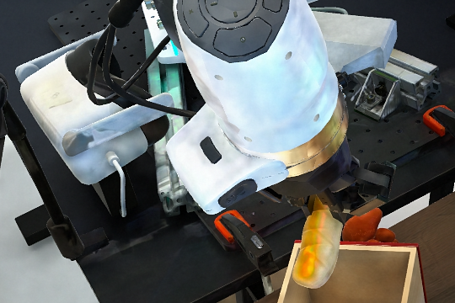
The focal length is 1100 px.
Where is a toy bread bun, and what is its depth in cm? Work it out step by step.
Position in the image: (322, 228)
Endpoints: (301, 239), (339, 248)
Apparent size = √((339 - 301)² + (248 - 239)²) = 39 px
True size ≈ 3.3 cm
Depth = focal length × true size / apparent size = 1100 × 3.3 / 39 = 93.1 cm
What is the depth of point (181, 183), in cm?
119.5
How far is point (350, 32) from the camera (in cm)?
82.6
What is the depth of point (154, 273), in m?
1.173
